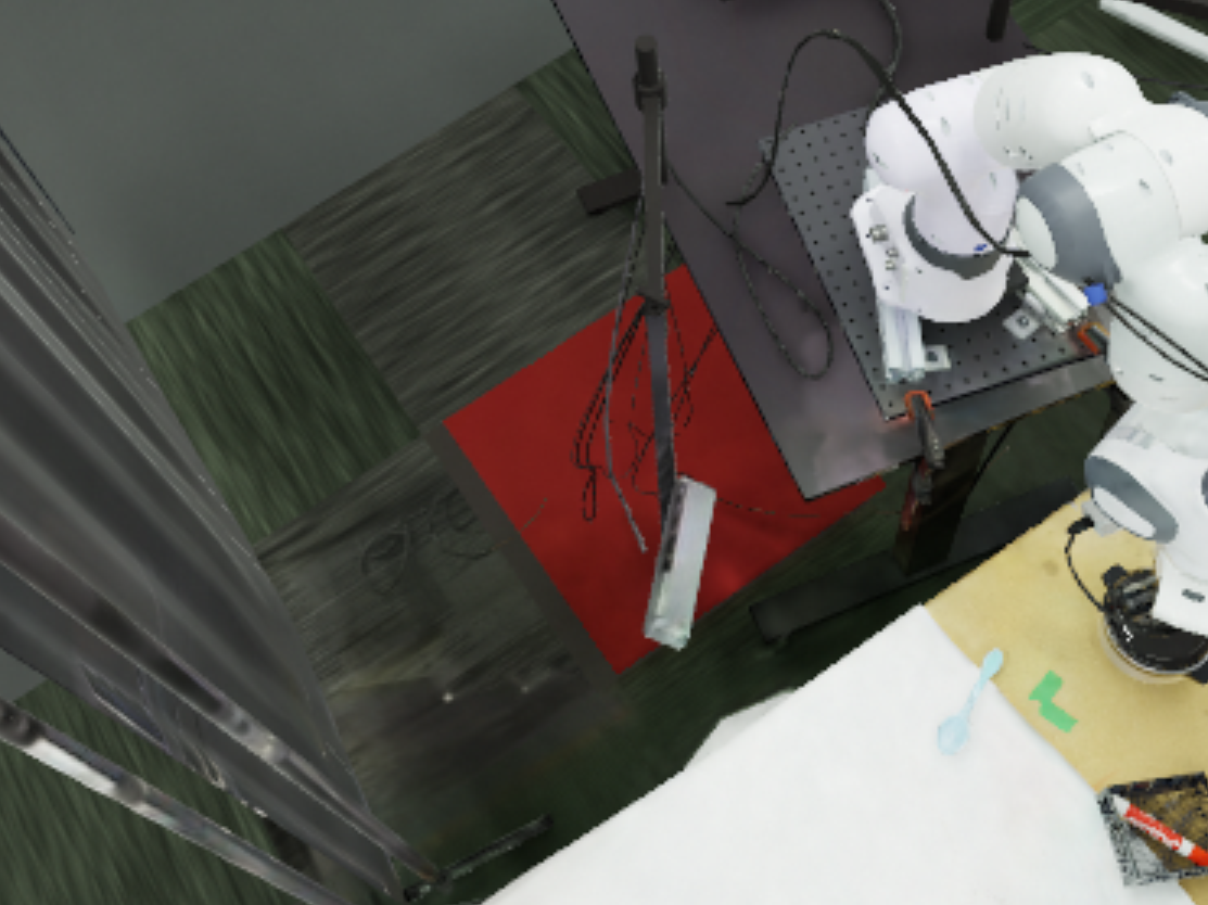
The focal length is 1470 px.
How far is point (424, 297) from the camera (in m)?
3.06
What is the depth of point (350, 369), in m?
3.01
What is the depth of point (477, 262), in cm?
308.8
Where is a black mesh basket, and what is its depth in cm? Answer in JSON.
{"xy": [1160, 877], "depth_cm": 162.9}
